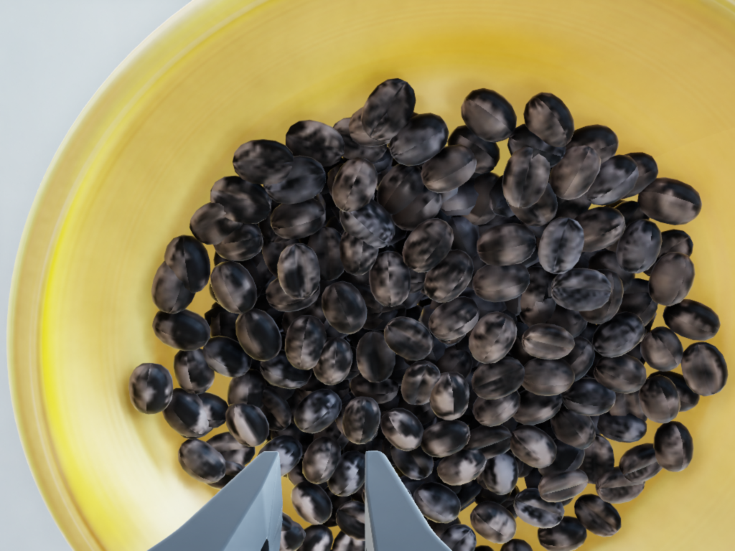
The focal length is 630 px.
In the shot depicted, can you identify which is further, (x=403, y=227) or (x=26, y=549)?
(x=26, y=549)

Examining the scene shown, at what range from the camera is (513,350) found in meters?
0.132

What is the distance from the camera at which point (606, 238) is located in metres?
0.118

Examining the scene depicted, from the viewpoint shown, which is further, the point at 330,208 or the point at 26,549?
the point at 26,549

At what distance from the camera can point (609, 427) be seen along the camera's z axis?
0.136 meters

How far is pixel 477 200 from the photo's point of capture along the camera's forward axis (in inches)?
4.76

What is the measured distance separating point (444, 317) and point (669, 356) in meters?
0.046

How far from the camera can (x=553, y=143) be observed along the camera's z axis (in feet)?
0.366

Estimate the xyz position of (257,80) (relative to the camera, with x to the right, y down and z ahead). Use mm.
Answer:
(-18, -32, 104)

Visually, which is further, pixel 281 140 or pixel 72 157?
pixel 281 140

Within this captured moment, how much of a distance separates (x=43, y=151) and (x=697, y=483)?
0.529ft

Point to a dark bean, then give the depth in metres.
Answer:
(319, 407), 0.129 metres

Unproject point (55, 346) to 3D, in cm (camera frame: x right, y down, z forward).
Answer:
(-5.3, 1.2, 10.6)

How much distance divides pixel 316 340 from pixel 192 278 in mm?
27

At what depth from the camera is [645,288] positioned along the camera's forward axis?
127 mm

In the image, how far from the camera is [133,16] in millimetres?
133

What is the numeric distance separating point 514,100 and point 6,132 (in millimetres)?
111

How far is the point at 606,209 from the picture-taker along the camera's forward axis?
0.118 m
